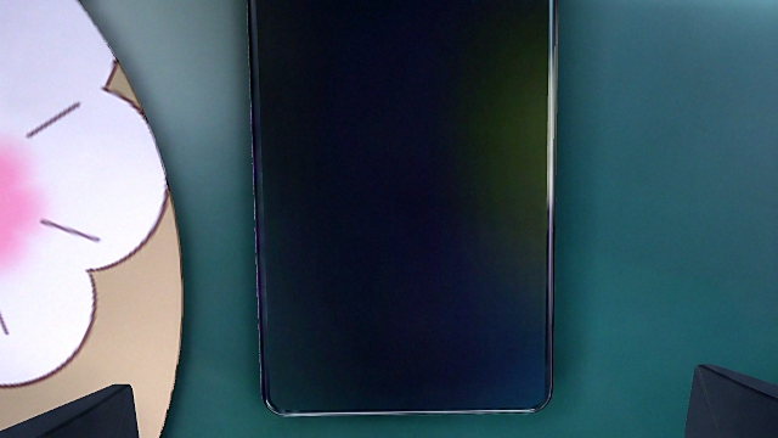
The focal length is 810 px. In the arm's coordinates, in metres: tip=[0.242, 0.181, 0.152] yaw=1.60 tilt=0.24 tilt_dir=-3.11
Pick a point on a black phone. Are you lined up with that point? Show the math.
Black phone: pixel (451, 267)
Going straight down, the gripper lands at: (405, 313)
Offset right in the image ≈ 0.011 m
Offset up in the image ≈ 0.012 m
Image right, in the arm's axes = (cos(yaw), sin(yaw)) = (cos(1.60), sin(1.60)) = (-0.029, 1.000)
Image up, in the arm's axes = (-sin(yaw), cos(yaw)) = (-1.000, -0.029)
Move = offset right × image right + offset up × image up = 0.011 × (-0.029, 1.000) + 0.012 × (-1.000, -0.029) = (-0.012, 0.011) m
New position = tip + move = (0.242, 0.181) + (-0.012, 0.011) = (0.230, 0.192) m
Length of the move = √((-0.012)² + 0.011²) = 0.016 m
Lined up (within 0.02 m)? 0.016 < 0.02, so yes
